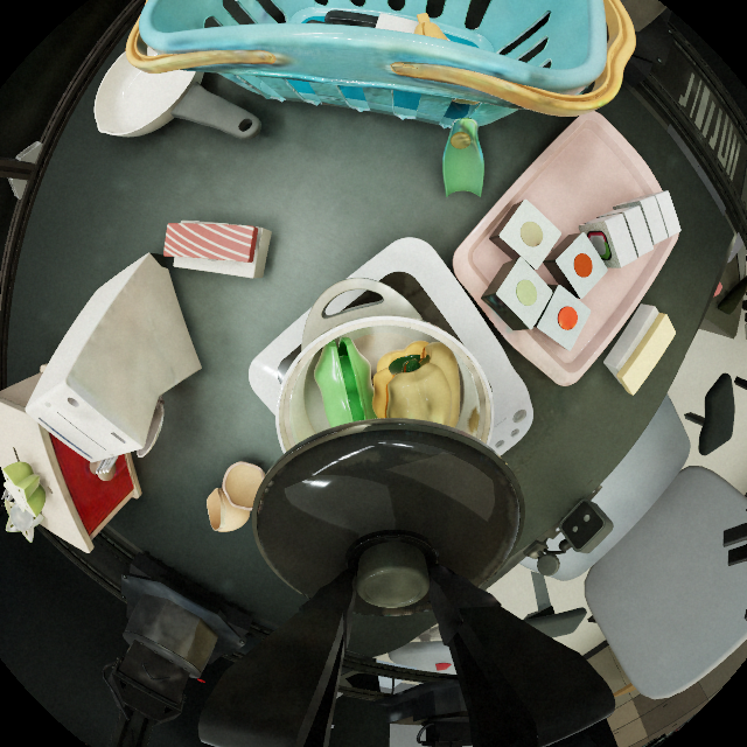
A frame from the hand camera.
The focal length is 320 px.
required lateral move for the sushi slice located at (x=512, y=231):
Right
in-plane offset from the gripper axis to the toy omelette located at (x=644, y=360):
Right 22.2 cm, up 5.4 cm
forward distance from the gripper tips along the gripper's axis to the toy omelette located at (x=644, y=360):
12.1 cm
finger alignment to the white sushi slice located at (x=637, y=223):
Right 19.2 cm, up 16.3 cm
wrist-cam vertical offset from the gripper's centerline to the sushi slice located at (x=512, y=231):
Up 14.0 cm
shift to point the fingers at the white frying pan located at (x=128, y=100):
Left 24.0 cm, up 30.5 cm
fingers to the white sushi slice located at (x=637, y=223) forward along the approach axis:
11.2 cm
